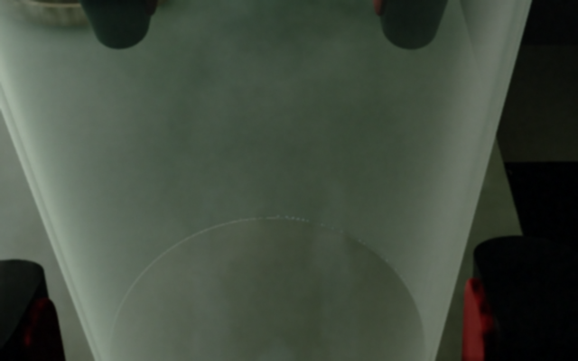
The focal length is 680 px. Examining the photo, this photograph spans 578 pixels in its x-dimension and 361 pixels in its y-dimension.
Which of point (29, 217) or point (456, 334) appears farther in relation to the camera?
point (29, 217)

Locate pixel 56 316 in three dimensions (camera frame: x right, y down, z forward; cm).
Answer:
(-5.8, 3.4, 16.9)

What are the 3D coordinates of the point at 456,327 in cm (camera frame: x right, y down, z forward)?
(7.9, 6.9, 32.0)

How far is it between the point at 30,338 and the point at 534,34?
186.1 cm

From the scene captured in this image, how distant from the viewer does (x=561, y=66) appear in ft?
5.789

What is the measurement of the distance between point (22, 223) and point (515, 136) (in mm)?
1372

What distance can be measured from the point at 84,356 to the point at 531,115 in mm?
1488

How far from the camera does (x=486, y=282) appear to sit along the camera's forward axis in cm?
15.4

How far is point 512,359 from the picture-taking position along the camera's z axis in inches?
5.38

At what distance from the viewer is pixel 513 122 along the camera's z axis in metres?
1.599

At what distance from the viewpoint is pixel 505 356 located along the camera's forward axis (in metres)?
0.137

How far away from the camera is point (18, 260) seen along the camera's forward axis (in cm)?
17.8

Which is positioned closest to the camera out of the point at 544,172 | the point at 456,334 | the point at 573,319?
the point at 573,319

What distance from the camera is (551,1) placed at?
5.724ft

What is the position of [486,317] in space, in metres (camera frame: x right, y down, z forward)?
(0.042, 0.029, 0.144)

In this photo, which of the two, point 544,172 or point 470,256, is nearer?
point 470,256

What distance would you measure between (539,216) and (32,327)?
766mm

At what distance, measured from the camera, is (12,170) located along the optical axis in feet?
1.310

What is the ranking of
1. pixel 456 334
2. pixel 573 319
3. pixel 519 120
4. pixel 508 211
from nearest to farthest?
pixel 573 319
pixel 456 334
pixel 508 211
pixel 519 120

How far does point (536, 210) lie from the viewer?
0.832 m

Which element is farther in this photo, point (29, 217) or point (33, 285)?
point (29, 217)

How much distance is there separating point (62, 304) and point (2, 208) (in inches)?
3.19
